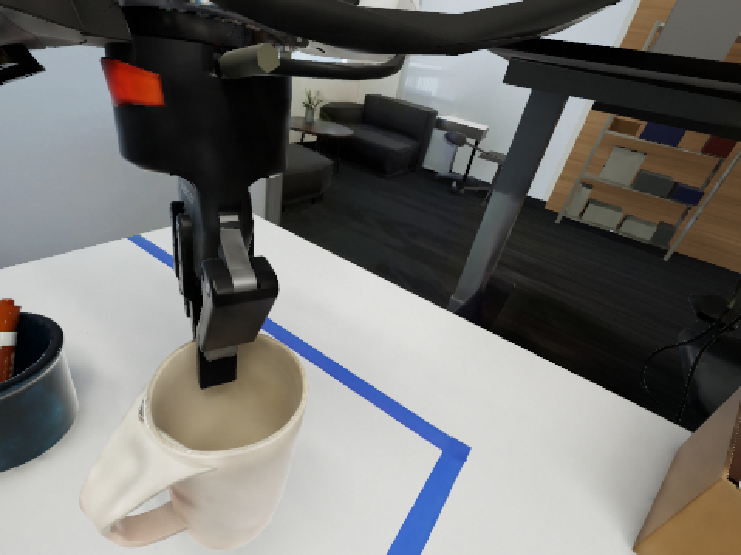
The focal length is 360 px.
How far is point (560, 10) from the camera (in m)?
0.064
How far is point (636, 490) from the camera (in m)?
0.392
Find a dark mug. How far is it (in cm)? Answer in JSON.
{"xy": [39, 407], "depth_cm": 29.3}
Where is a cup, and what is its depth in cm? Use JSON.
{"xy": [240, 441], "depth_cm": 25.7}
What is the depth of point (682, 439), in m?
0.469
